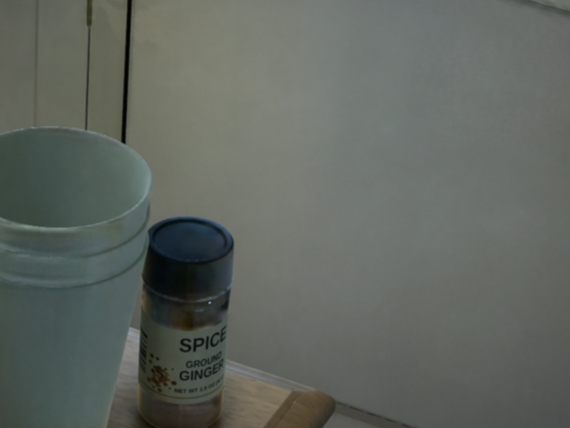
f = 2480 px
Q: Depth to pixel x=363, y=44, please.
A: ~7.3 feet
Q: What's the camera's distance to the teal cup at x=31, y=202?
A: ~3.9 feet
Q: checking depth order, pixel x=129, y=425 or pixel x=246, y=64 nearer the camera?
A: pixel x=129, y=425
